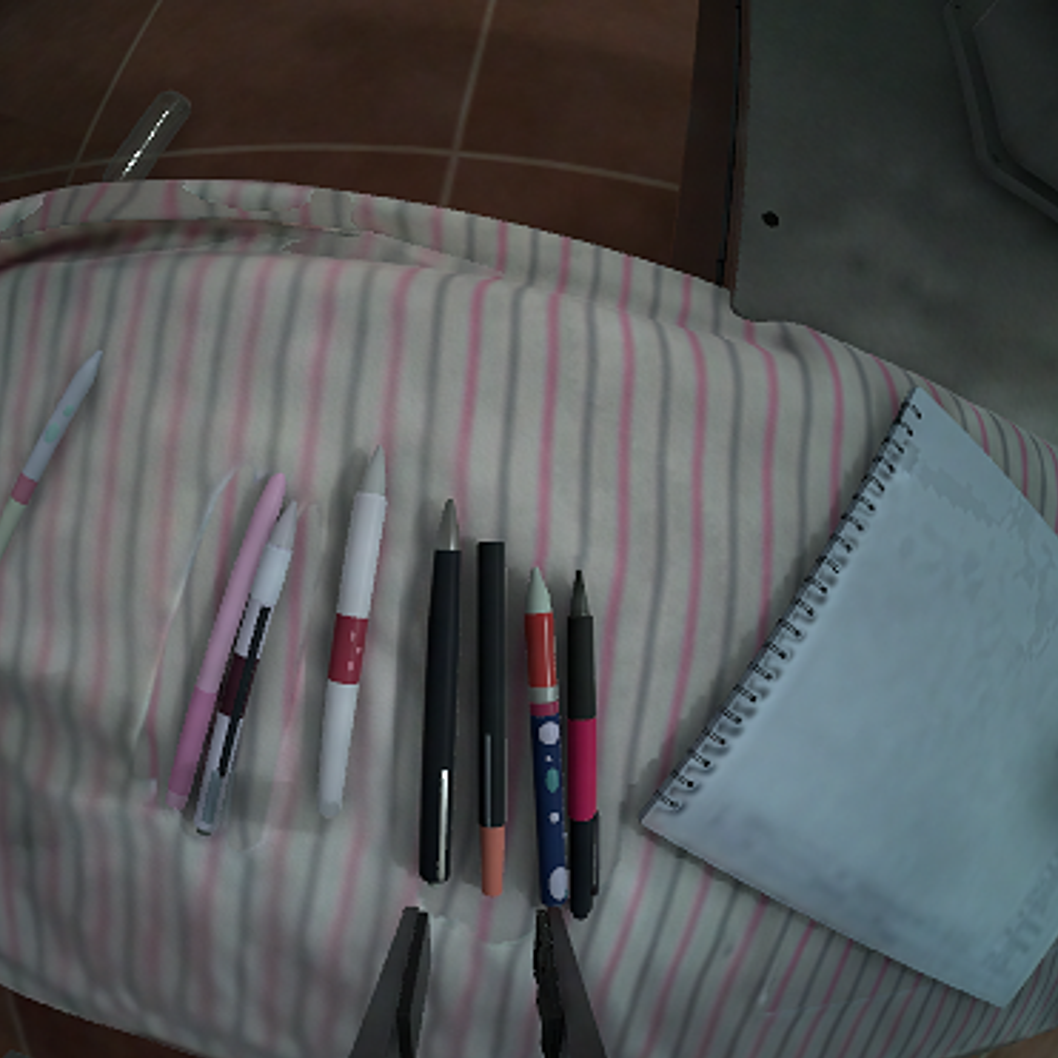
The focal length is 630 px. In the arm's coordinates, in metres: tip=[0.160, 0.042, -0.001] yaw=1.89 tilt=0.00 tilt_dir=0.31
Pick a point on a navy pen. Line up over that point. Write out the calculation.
Navy pen: pixel (546, 759)
Spot straight below the gripper: (485, 852)
Offset right in the image ≈ 0.022 m
Offset up in the image ≈ 0.037 m
Image right, in the arm's axes = (cos(yaw), sin(yaw)) = (cos(1.89), sin(1.89)) = (-0.314, 0.949)
Image up, in the arm's axes = (-sin(yaw), cos(yaw)) = (-0.949, -0.314)
Move = offset right × image right + offset up × image up = 0.022 × (-0.314, 0.949) + 0.037 × (-0.949, -0.314) = (-0.042, 0.009) m
Target = tip + move = (0.160, 0.042) + (-0.042, 0.009) = (0.118, 0.051) m
Distance to move = √((-0.042)² + 0.009²) = 0.043 m
Already lined up (within 0.02 m)? 0.043 ≥ 0.02, so no
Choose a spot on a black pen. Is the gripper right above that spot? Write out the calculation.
Black pen: pixel (494, 825)
Spot straight below the gripper: (485, 852)
Offset right in the image ≈ 0.004 m
Offset up in the image ≈ 0.011 m
Image right, in the arm's axes = (cos(yaw), sin(yaw)) = (cos(1.89), sin(1.89)) = (-0.314, 0.949)
Image up, in the arm's axes = (-sin(yaw), cos(yaw)) = (-0.949, -0.314)
Move = offset right × image right + offset up × image up = 0.004 × (-0.314, 0.949) + 0.011 × (-0.949, -0.314) = (-0.012, 0.000) m
Target = tip + move = (0.160, 0.042) + (-0.012, 0.000) = (0.148, 0.042) m
Distance to move = √((-0.012)² + 0.000²) = 0.012 m
Lined up (within 0.02 m)? 0.012 < 0.02, so yes
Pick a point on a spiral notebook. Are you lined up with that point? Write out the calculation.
Spiral notebook: pixel (845, 779)
Spot straight below the gripper: (485, 852)
Offset right in the image ≈ 0.146 m
Offset up in the image ≈ 0.018 m
Image right, in the arm's axes = (cos(yaw), sin(yaw)) = (cos(1.89), sin(1.89)) = (-0.314, 0.949)
Image up, in the arm's axes = (-sin(yaw), cos(yaw)) = (-0.949, -0.314)
Move = offset right × image right + offset up × image up = 0.146 × (-0.314, 0.949) + 0.018 × (-0.949, -0.314) = (-0.063, 0.133) m
Target = tip + move = (0.160, 0.042) + (-0.063, 0.133) = (0.097, 0.175) m
Distance to move = √((-0.063)² + 0.133²) = 0.147 m
Lined up (within 0.02 m)? 0.147 ≥ 0.02, so no
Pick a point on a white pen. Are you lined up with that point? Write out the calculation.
White pen: pixel (269, 577)
Spot straight below the gripper: (485, 852)
Offset right in the image ≈ -0.076 m
Offset up in the image ≈ 0.101 m
Image right, in the arm's axes = (cos(yaw), sin(yaw)) = (cos(1.89), sin(1.89)) = (-0.314, 0.949)
Image up, in the arm's axes = (-sin(yaw), cos(yaw)) = (-0.949, -0.314)
Move = offset right × image right + offset up × image up = -0.076 × (-0.314, 0.949) + 0.101 × (-0.949, -0.314) = (-0.072, -0.104) m
Target = tip + move = (0.160, 0.042) + (-0.072, -0.104) = (0.088, -0.062) m
Distance to move = √((-0.072)² + (-0.104)²) = 0.126 m
Lined up (within 0.02 m)? 0.126 ≥ 0.02, so no
